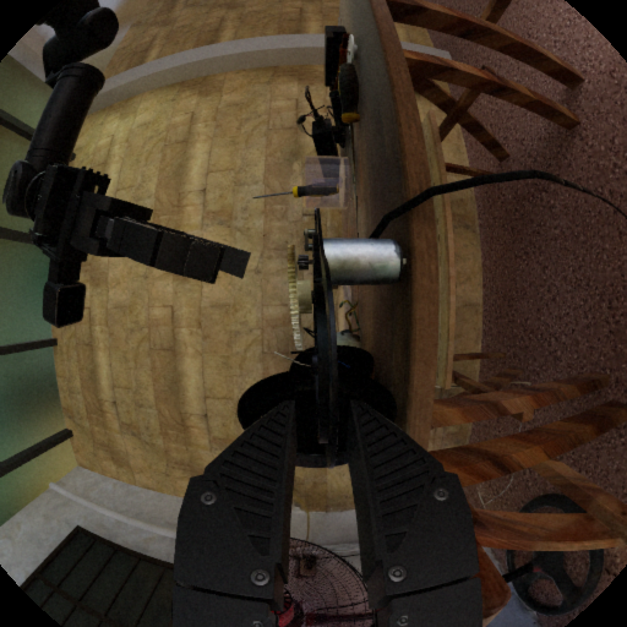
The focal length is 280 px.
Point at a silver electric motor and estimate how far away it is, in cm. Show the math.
Pixel: (387, 257)
Endpoints: (364, 239), (364, 285)
Apparent span = 285 - 239 = 46 px
Physical span: about 3.4 cm
Depth = focal length * physical span / apparent span = 280 * 3.4 / 46 = 20.7 cm
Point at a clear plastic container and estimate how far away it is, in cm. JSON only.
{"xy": [322, 194], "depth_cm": 48.6}
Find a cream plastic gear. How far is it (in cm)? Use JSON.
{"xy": [301, 298], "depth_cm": 17.0}
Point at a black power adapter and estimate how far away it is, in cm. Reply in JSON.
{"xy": [322, 143], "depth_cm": 49.3}
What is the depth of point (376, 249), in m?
0.189
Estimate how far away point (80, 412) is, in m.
1.227
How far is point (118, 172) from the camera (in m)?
1.177
